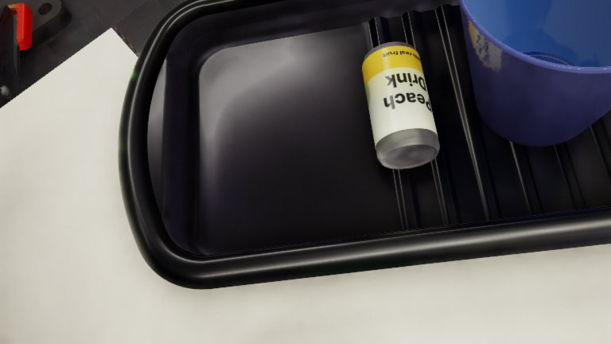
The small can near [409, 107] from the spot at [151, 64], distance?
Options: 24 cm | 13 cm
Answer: 13 cm
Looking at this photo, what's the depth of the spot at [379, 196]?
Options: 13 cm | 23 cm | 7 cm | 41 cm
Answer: 23 cm
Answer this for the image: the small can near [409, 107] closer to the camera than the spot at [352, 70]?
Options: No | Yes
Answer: Yes
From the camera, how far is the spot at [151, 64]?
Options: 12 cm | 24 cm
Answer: 24 cm
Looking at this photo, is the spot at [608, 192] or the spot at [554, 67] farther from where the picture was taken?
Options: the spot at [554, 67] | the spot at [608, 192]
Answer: the spot at [608, 192]
